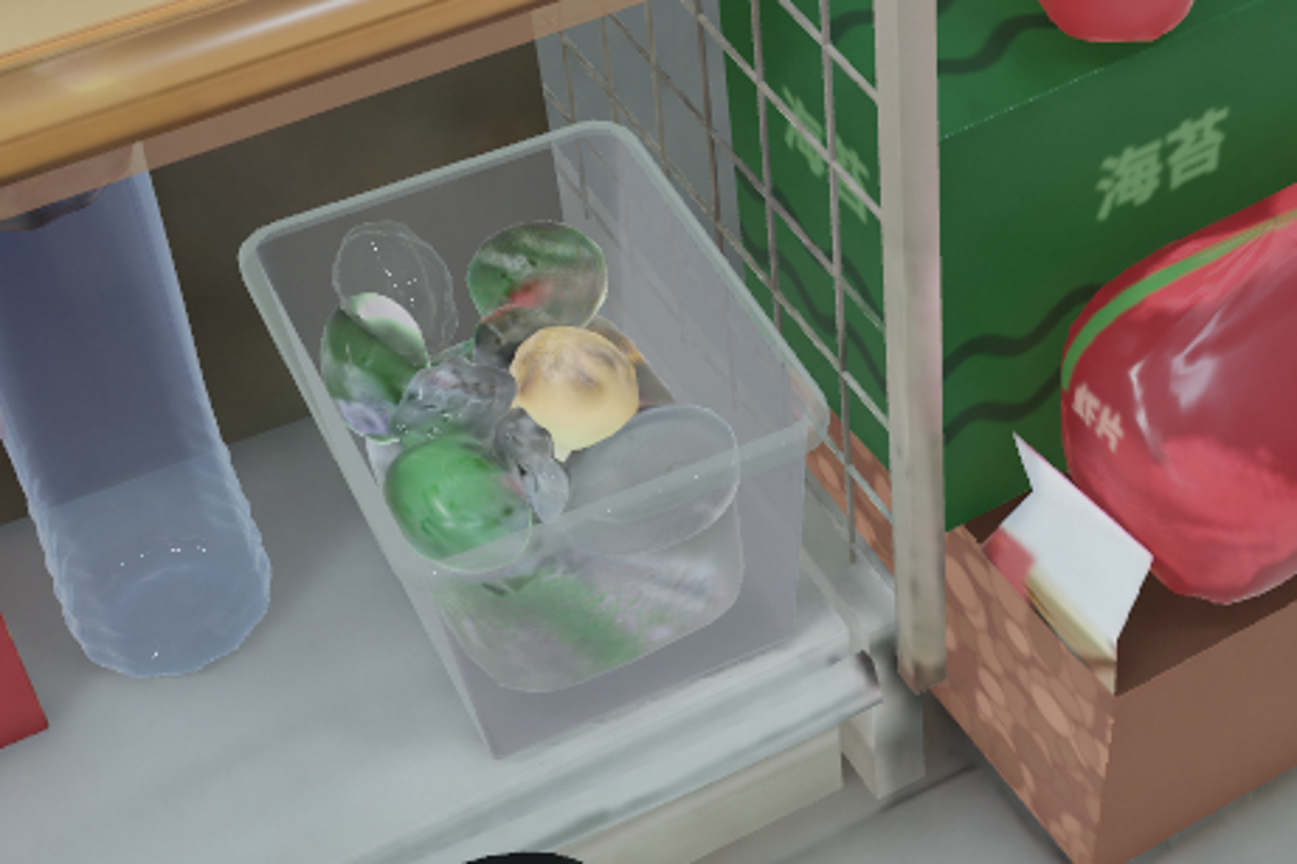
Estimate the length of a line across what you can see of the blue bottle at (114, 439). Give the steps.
Physical size ≈ 6.8 cm
Edges: (17, 472), (210, 407)
Size in pixels = sqrt((210 - 17)^2 + (472 - 407)^2) = 204 px
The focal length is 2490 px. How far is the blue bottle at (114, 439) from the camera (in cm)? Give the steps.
Distance from the camera = focal length * physical size / size in pixels = 2490 * 6.8 / 204 = 83.0 cm
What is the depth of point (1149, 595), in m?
0.967
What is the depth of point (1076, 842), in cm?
102.5
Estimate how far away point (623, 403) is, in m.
0.907
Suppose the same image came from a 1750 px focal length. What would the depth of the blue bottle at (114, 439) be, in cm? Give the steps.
Distance from the camera = focal length * physical size / size in pixels = 1750 * 6.8 / 204 = 58.3 cm
